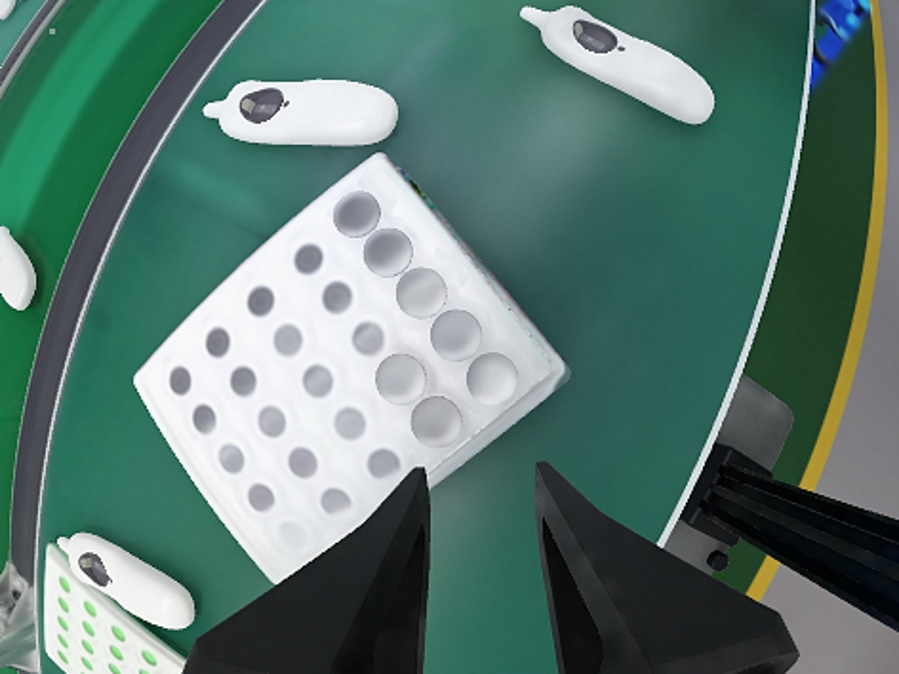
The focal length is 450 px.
Relative to the fingertips, is the white handheld gadget @ x=357, y=107 or the point at x=261, y=549 nearer?
Answer:
The point at x=261, y=549.
Before approaching the point at x=408, y=345, how far must I move horizontally and vertically to be lined up?
Answer:
2.6 centimeters to the left and 0.8 centimeters up.
Determine the vertical component, in the gripper camera image, of the point at x=355, y=494's offset from the gripper's pointing line.
Answer:
4.5 centimeters down.
In the left-right direction, how far is the round grey disc @ x=437, y=412 from the fingers?
Answer:
1.5 centimeters to the left.
What's the left-right separation from the fingertips to the white tray @ x=301, y=372?
Answer:
7.0 centimeters to the left.
